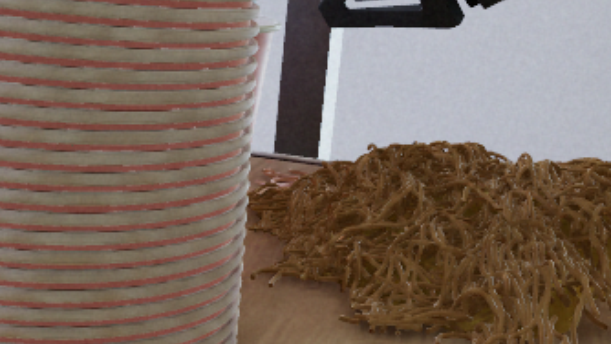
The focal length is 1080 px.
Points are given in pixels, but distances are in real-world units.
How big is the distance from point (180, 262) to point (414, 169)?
0.966 feet

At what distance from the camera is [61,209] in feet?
1.292

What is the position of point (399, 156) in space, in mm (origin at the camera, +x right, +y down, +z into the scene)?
(60, -10, 681)

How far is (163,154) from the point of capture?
402 mm

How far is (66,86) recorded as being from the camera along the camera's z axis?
384mm

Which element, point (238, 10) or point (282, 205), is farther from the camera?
point (282, 205)

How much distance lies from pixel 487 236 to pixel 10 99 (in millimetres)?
302

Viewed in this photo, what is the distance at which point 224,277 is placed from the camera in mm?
459

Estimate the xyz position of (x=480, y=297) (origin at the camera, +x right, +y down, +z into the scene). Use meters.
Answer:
(0.091, 0.065, 0.555)

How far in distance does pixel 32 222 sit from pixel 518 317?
9.97 inches

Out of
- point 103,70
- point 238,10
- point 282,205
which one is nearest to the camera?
point 103,70

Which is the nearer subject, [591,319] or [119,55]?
[119,55]

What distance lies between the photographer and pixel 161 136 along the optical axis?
40.0 cm

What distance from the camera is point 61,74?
378 millimetres

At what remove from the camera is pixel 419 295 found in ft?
1.859

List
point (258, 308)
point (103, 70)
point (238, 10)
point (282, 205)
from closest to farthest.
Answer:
1. point (103, 70)
2. point (238, 10)
3. point (258, 308)
4. point (282, 205)

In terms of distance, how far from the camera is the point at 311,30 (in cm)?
104.5

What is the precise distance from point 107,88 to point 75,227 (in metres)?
0.052

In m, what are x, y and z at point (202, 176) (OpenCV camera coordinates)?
(-0.040, 0.002, 0.419)

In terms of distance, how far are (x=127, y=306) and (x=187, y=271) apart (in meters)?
0.030

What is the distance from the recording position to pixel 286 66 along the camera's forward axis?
1057mm

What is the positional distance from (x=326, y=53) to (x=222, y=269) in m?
0.624
